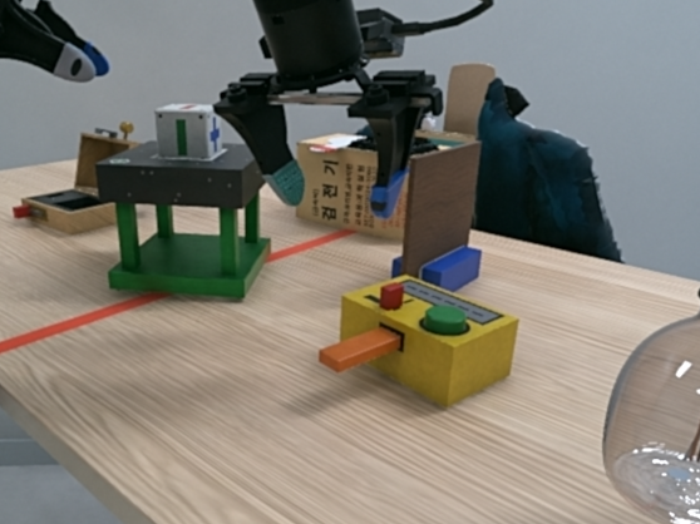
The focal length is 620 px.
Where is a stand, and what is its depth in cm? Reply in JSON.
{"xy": [176, 265], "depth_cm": 59.0}
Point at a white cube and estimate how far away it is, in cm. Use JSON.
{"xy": [185, 132], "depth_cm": 55.3}
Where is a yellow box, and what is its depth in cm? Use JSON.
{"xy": [433, 339], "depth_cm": 39.7}
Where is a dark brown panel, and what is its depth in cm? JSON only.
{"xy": [429, 206], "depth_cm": 55.3}
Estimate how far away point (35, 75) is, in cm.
120.4
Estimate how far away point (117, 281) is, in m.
0.575
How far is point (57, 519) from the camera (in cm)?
137.5
